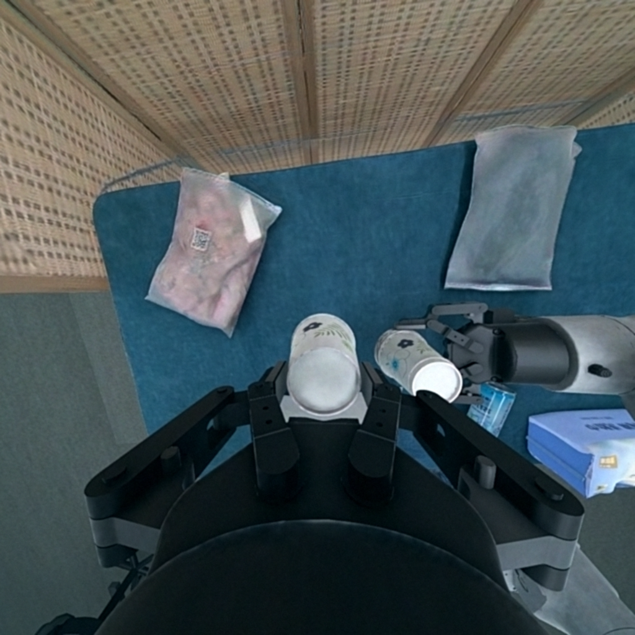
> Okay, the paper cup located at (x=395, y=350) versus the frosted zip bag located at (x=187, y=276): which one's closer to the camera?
I'd say the paper cup.
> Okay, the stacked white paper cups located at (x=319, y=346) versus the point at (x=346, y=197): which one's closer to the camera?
I'd say the stacked white paper cups located at (x=319, y=346).
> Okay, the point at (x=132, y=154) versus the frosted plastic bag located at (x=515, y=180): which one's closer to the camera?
I'd say the frosted plastic bag located at (x=515, y=180).
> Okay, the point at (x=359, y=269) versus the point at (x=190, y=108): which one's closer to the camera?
I'd say the point at (x=359, y=269).
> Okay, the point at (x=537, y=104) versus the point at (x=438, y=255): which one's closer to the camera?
I'd say the point at (x=438, y=255).
